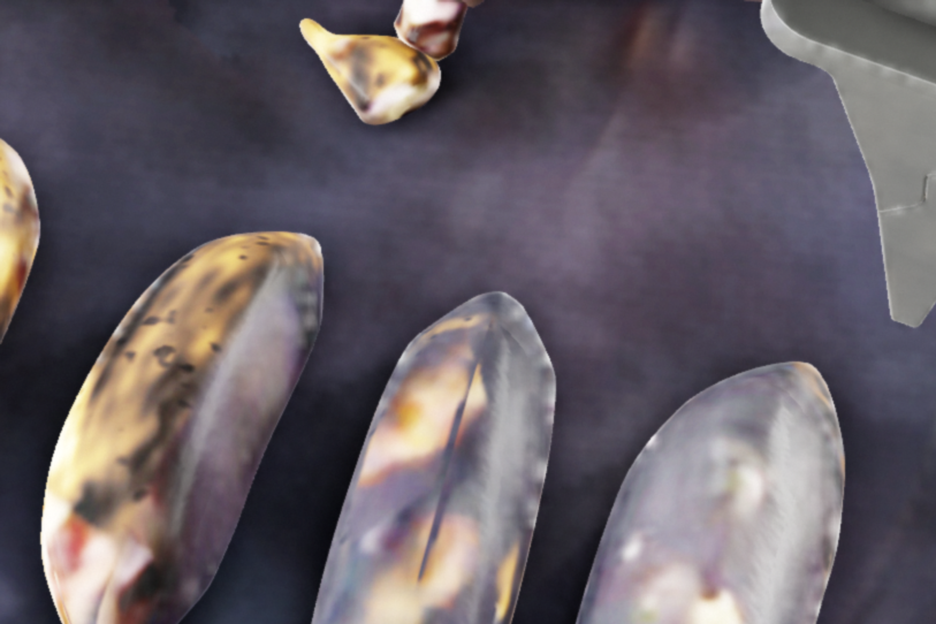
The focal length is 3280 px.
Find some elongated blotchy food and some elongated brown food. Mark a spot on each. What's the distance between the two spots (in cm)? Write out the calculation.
Elongated blotchy food: pixel (438, 554), depth ≈ 46.0 cm
Elongated brown food: pixel (109, 480), depth ≈ 46.1 cm
Gap across the image ≈ 4.7 cm
Depth gap = 46.1 - 46.0 = 0.1 cm
Total distance = √(gap across the image² + depth gap²) = √(4.7² + 0.1²) = 4.7 cm
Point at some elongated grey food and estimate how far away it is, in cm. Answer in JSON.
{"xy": [751, 517], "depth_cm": 47.0}
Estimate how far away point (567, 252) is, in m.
0.528
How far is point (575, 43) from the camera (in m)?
0.555
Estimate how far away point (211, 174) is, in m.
0.528
